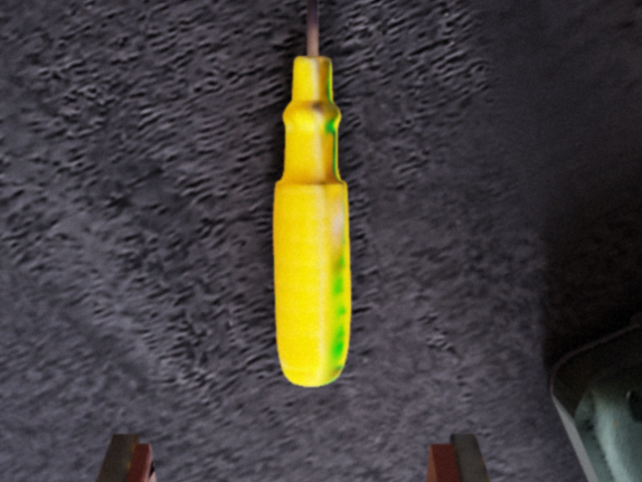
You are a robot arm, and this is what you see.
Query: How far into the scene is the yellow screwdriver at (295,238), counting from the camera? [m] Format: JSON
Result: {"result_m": 0.163}
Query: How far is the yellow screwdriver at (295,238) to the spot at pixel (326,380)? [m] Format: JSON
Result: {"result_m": 0.032}
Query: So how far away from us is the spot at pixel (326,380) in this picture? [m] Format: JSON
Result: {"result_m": 0.169}
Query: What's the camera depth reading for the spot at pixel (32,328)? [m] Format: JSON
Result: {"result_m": 0.179}
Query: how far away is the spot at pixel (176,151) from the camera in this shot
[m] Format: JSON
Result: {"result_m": 0.174}
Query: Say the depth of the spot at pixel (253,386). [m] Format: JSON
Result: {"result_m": 0.183}
